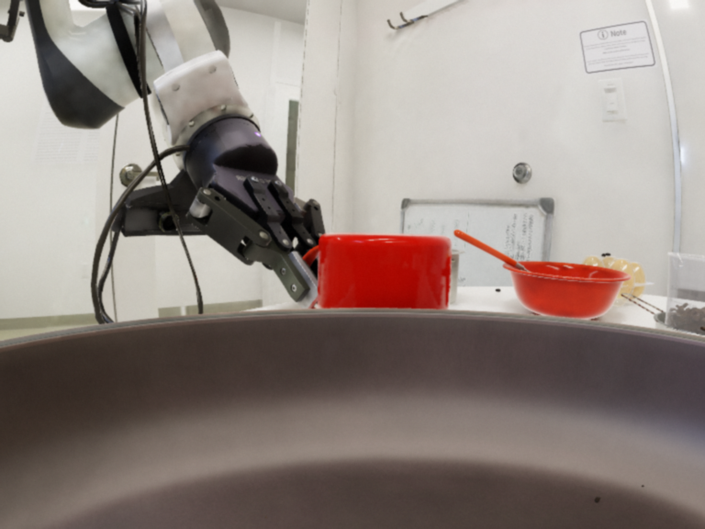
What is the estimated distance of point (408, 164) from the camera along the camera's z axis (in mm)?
1295

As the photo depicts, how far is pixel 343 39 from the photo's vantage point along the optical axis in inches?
57.60

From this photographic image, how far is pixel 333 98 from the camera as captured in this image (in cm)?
148.0

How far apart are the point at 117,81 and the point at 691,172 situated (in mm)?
987

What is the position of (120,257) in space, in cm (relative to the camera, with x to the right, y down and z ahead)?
(-81.9, -2.4, 107.2)

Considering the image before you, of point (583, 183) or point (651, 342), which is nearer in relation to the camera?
point (651, 342)

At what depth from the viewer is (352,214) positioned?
1609 millimetres

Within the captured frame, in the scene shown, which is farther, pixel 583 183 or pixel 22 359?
pixel 583 183

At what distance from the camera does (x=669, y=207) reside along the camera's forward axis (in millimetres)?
573

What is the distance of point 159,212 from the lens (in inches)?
11.58

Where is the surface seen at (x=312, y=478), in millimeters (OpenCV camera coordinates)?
(-14, 78, 112)

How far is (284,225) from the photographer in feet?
0.885

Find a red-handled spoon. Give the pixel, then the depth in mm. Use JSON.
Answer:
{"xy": [461, 233], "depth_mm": 404}

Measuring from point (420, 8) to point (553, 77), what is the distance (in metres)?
0.665

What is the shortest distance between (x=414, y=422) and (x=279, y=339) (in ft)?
0.215

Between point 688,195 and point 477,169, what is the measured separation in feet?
2.096

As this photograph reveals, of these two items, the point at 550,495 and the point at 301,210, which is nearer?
the point at 550,495

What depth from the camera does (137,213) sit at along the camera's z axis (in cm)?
27.6
